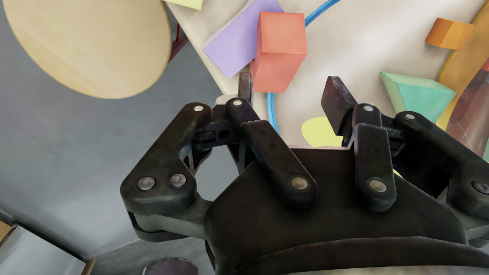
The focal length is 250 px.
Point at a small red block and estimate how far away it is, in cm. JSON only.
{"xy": [283, 40], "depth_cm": 19.3}
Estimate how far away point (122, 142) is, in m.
1.50
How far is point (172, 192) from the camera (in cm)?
7.7
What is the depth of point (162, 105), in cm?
138.4
